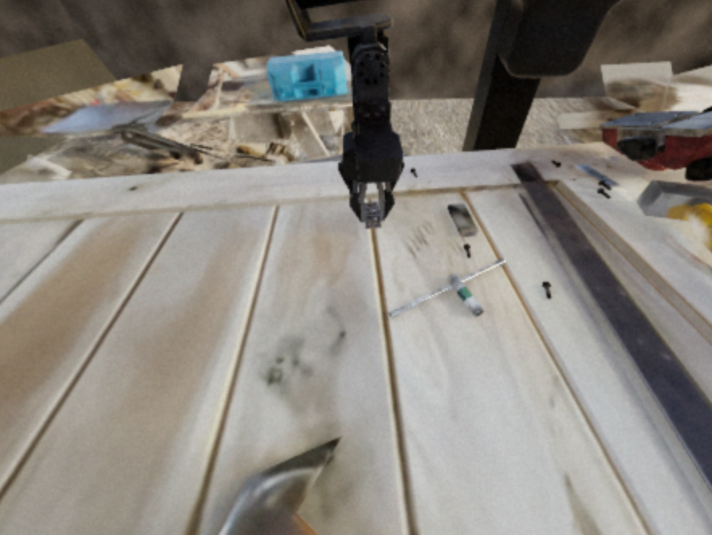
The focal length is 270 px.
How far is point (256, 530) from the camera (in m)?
0.219
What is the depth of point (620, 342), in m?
0.315
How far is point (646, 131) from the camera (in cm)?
48.6
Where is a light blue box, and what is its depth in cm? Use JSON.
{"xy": [292, 78], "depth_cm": 154.1}
